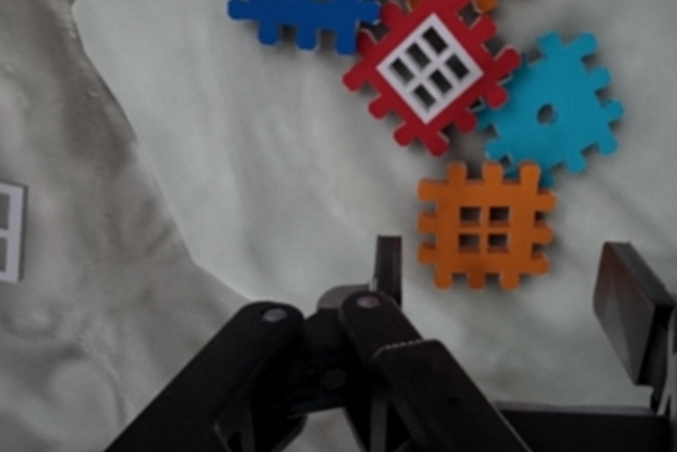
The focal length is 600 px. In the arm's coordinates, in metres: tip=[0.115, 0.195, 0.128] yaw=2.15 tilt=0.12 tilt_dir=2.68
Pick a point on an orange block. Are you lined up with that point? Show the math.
Orange block: at (453, 198)
Spot straight below the gripper: (459, 208)
Gap right in the picture ≈ -0.004 m
Gap up in the picture ≈ 0.006 m
Picture right, in the arm's axes = (cos(yaw), sin(yaw)) = (cos(2.15), sin(2.15)) = (-0.547, 0.837)
Picture up, in the arm's axes = (-sin(yaw), cos(yaw)) = (-0.837, -0.547)
Move = gap right × picture right + gap up × picture up = -0.004 × (-0.547, 0.837) + 0.006 × (-0.837, -0.547) = (-0.003, -0.007) m
Target = tip + move = (0.115, 0.195) + (-0.003, -0.007) = (0.112, 0.188) m
Distance to move = √((-0.003)² + (-0.007)²) = 0.008 m
Lined up (within 0.02 m)? 0.008 < 0.02, so yes
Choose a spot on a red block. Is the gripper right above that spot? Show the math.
Red block: at (464, 117)
Spot straight below the gripper: (459, 208)
Gap right in the picture ≈ -0.003 m
Gap up in the picture ≈ 0.034 m
Picture right, in the arm's axes = (cos(yaw), sin(yaw)) = (cos(2.15), sin(2.15)) = (-0.547, 0.837)
Picture up, in the arm's axes = (-sin(yaw), cos(yaw)) = (-0.837, -0.547)
Move = gap right × picture right + gap up × picture up = -0.003 × (-0.547, 0.837) + 0.034 × (-0.837, -0.547) = (-0.027, -0.021) m
Target = tip + move = (0.115, 0.195) + (-0.027, -0.021) = (0.088, 0.174) m
Distance to move = √((-0.027)² + (-0.021)²) = 0.034 m
Lined up (within 0.02 m)? 0.034 ≥ 0.02, so no
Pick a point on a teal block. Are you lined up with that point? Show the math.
Teal block: at (532, 141)
Spot straight below the gripper: (459, 208)
Gap right in the picture ≈ 0.023 m
Gap up in the picture ≈ 0.026 m
Picture right, in the arm's axes = (cos(yaw), sin(yaw)) = (cos(2.15), sin(2.15)) = (-0.547, 0.837)
Picture up, in the arm's axes = (-sin(yaw), cos(yaw)) = (-0.837, -0.547)
Move = gap right × picture right + gap up × picture up = 0.023 × (-0.547, 0.837) + 0.026 × (-0.837, -0.547) = (-0.034, 0.005) m
Target = tip + move = (0.115, 0.195) + (-0.034, 0.005) = (0.081, 0.200) m
Distance to move = √((-0.034)² + 0.005²) = 0.034 m
Lined up (within 0.02 m)? 0.034 ≥ 0.02, so no
